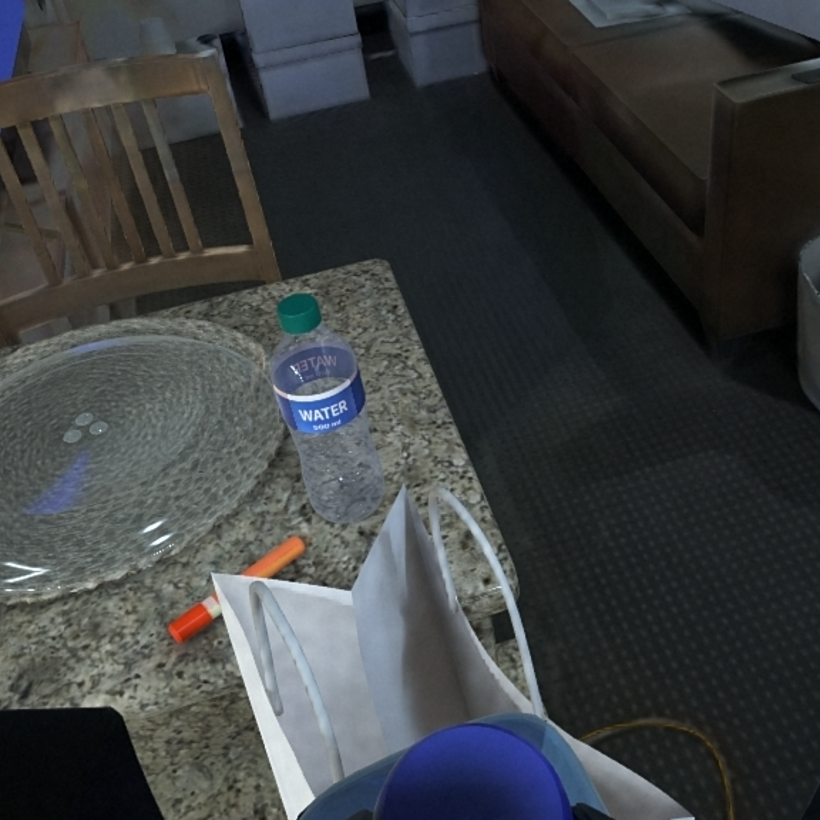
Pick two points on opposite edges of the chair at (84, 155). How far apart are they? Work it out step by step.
Actual size ≈ 36.3 cm
Opposite edges: (63, 67), (120, 300)
Apparent size = √((120 - 63)² + (300 - 67)²) = 240 px
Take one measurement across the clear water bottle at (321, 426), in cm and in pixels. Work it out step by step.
Actual size ≈ 5.9 cm
Opposite edges: (291, 434), (367, 415)
Apparent size = √((367 - 291)² + (434 - 415)²) = 78 px
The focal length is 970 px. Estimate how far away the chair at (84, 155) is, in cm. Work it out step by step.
Distance = focal length · actual size / apparent size = 970 · 36.3 / 240 = 146.7 cm
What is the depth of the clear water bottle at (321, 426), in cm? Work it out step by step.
Distance = focal length · actual size / apparent size = 970 · 5.9 / 78 = 73.4 cm
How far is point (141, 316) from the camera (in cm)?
105.4
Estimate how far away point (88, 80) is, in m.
1.39
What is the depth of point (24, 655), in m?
0.73
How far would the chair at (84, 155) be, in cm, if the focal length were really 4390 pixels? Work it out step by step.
Distance = focal length · actual size / apparent size = 4390 · 36.3 / 240 = 664.0 cm
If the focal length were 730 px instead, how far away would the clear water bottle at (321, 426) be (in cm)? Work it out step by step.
Distance = focal length · actual size / apparent size = 730 · 5.9 / 78 = 55.2 cm
